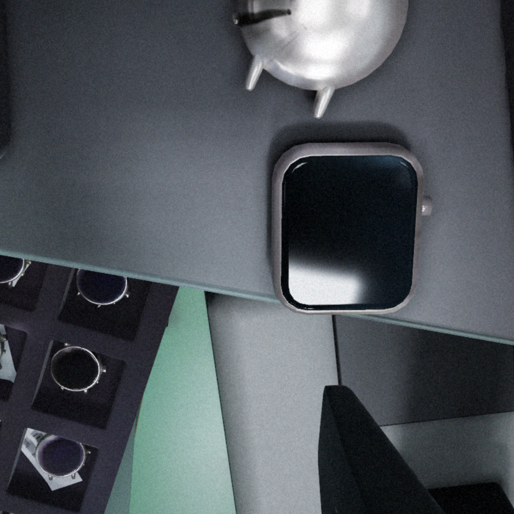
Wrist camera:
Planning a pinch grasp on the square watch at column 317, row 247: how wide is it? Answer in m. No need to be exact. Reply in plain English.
Around 0.04 meters across.
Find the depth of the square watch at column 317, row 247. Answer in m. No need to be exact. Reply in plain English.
Maybe 0.19 meters.
